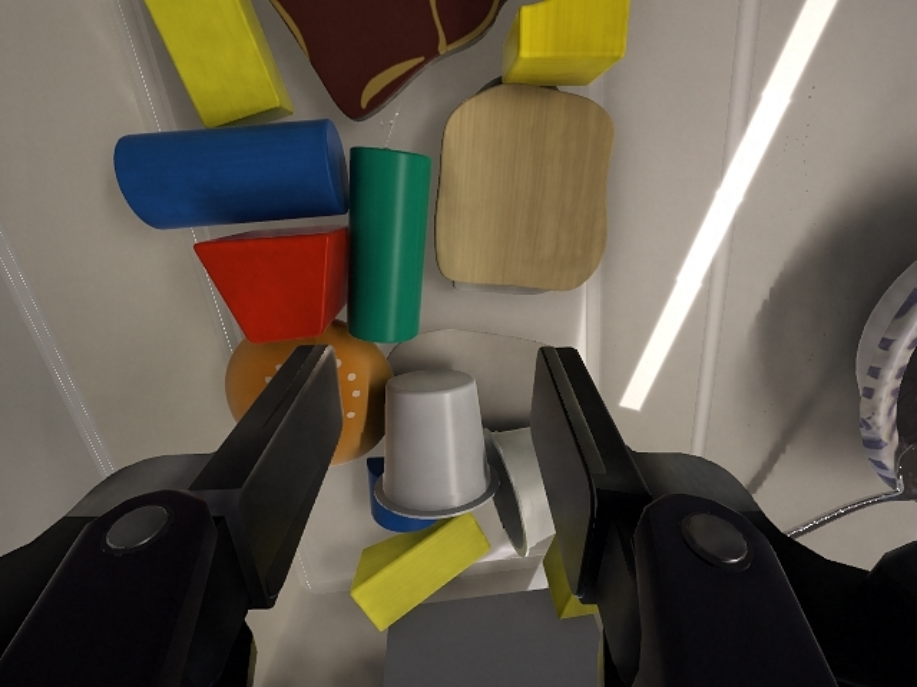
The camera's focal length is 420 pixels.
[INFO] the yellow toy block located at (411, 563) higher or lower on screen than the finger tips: lower
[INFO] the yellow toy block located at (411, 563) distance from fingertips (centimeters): 15
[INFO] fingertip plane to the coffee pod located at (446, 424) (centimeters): 5
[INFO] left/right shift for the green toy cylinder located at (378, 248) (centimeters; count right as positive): -2
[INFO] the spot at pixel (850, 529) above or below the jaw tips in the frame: below
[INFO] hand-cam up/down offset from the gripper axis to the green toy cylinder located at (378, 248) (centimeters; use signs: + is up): 1
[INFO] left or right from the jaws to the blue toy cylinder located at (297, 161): left
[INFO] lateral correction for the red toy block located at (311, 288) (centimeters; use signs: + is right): -4
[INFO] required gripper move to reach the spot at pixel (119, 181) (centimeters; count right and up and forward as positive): [-10, 3, 6]
